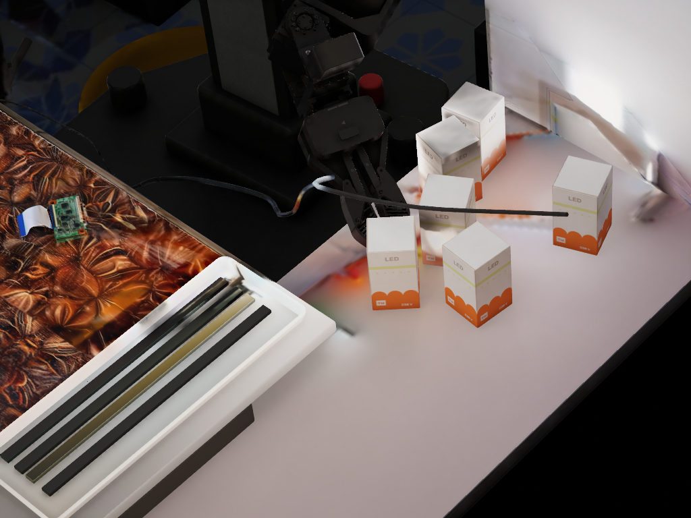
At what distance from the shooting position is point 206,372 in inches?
78.00

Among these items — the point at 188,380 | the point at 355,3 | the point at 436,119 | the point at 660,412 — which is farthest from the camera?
the point at 436,119

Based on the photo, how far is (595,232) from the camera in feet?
6.822

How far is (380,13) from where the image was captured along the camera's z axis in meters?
2.129

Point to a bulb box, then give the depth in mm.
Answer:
[590,198], 2047 mm

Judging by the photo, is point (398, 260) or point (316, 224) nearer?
point (398, 260)

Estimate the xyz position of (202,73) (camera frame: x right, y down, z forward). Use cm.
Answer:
(-21.4, -27.6, 300.3)

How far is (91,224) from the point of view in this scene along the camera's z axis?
214.0 cm

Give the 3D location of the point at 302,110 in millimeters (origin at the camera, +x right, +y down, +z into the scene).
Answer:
(-46, -158, 2149)

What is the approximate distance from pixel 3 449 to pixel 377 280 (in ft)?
1.348

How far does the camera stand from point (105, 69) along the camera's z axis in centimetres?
345.0

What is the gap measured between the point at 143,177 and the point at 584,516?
31.03 inches

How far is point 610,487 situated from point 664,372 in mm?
174

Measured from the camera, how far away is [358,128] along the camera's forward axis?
82.81 inches

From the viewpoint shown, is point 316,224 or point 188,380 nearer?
point 188,380

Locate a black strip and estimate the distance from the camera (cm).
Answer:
(226, 300), 203.8 cm

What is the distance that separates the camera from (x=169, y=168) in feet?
9.415

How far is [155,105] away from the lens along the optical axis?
9.723ft

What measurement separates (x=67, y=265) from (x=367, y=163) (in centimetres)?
33.1
